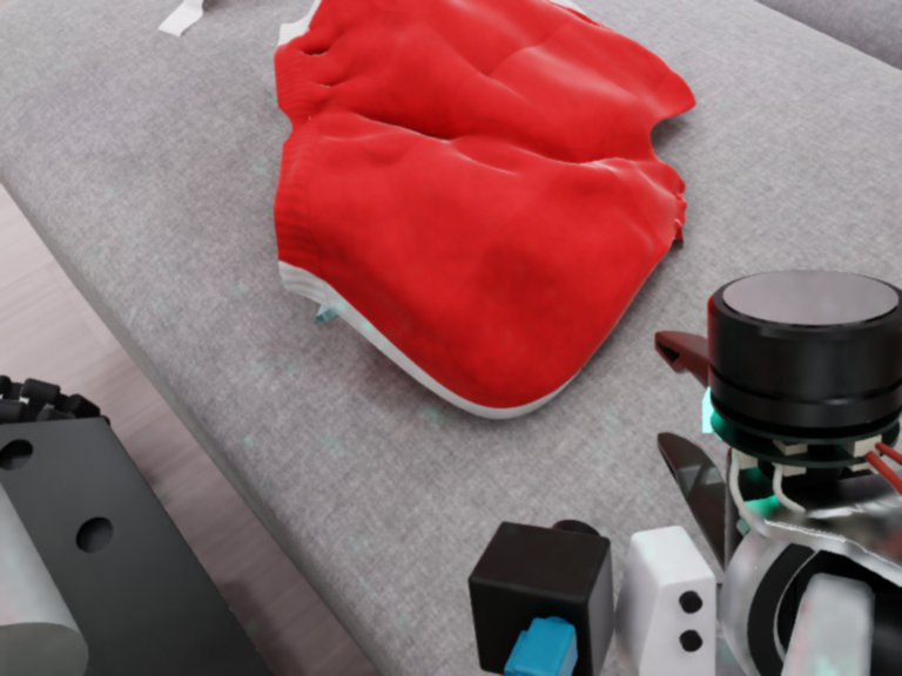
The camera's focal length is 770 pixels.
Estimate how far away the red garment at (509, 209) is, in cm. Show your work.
Actual span ≈ 21.8 cm
Edges: (273, 209), (685, 209)
Apparent span = 685 - 273 = 412 px
Depth = focal length × actual span / apparent span = 770 × 21.8 / 412 = 40.7 cm
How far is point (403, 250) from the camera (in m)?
0.347
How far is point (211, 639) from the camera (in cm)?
53.2
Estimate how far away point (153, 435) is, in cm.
81.2
